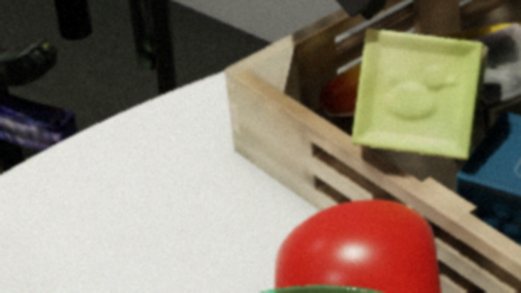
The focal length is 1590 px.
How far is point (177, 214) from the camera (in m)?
0.791
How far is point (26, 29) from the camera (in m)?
2.278
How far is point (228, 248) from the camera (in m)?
0.769
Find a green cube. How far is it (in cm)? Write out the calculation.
Position in the image: (410, 86)
Edge pixels: (412, 153), (427, 35)
Apparent span = sqrt((427 - 412)^2 + (153 - 35)^2) = 119 px
Physical span: about 5.3 cm
Distance = focal length * physical span / apparent span = 1590 * 5.3 / 119 = 70.8 cm
